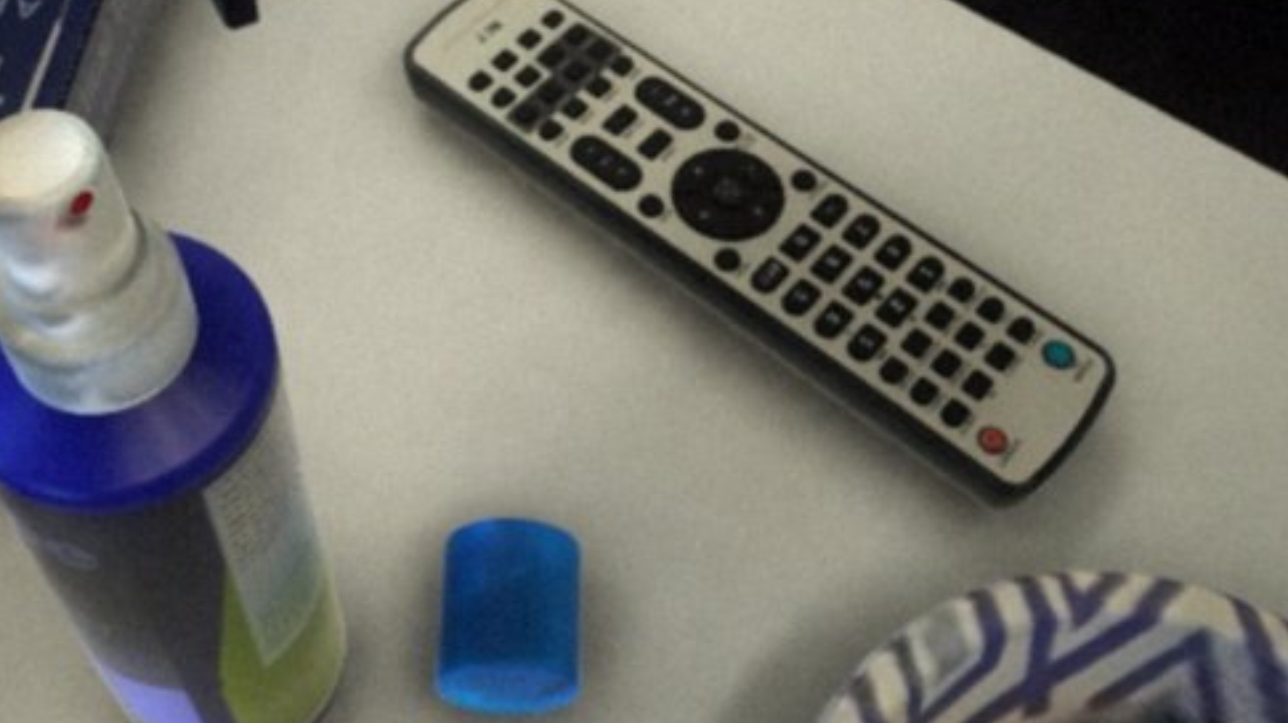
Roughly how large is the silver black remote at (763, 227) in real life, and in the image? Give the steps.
True size ≈ 20.5 cm
Opposite edges: (448, 3), (1075, 449)
Size in pixels = √((1075 − 448)² + (449 − 3)²) = 769 px
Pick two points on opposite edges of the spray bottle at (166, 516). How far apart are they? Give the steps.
True size ≈ 4.7 cm
Opposite edges: (36, 565), (305, 464)
Size in pixels = √((305 − 36)² + (565 − 464)²) = 287 px
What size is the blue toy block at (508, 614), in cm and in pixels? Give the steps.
True size ≈ 4.2 cm
Opposite edges: (508, 518), (508, 711)
Size in pixels = 711 − 518 = 193 px
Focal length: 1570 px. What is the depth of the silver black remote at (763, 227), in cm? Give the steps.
Depth = focal length × true size / size in pixels = 1570 × 20.5 / 769 = 41.9 cm
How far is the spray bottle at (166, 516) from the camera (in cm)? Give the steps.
Depth = focal length × true size / size in pixels = 1570 × 4.7 / 287 = 25.7 cm
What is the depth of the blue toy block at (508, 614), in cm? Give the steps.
Depth = focal length × true size / size in pixels = 1570 × 4.2 / 193 = 34.2 cm
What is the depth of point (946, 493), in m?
0.386
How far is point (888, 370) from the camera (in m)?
0.380
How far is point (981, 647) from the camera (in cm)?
32.4
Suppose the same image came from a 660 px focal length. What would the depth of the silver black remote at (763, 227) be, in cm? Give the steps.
Depth = focal length × true size / size in pixels = 660 × 20.5 / 769 = 17.6 cm
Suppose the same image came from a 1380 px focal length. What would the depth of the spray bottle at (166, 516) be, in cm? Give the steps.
Depth = focal length × true size / size in pixels = 1380 × 4.7 / 287 = 22.6 cm
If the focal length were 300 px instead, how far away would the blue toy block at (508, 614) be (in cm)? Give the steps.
Depth = focal length × true size / size in pixels = 300 × 4.2 / 193 = 6.5 cm
